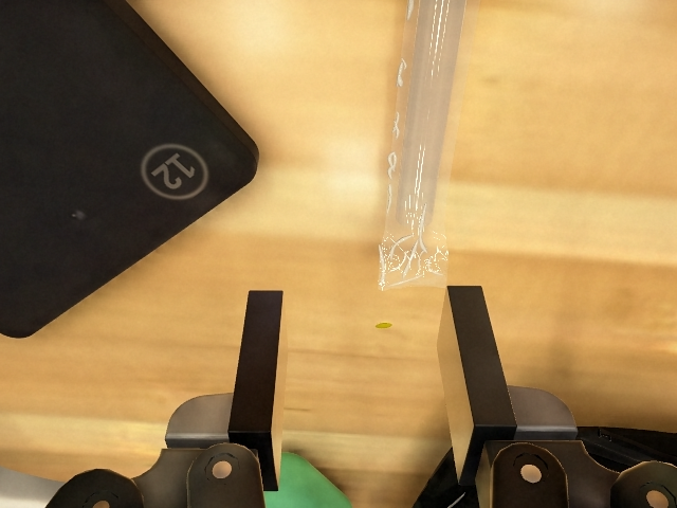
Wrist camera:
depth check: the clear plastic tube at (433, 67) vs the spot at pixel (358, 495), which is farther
spot at pixel (358, 495)
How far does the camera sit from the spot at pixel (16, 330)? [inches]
8.7
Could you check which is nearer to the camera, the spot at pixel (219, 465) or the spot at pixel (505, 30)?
spot at pixel (219, 465)
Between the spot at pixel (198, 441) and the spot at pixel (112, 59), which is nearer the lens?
spot at pixel (198, 441)
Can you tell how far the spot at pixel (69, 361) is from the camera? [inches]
9.8
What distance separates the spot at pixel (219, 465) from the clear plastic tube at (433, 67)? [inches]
4.4
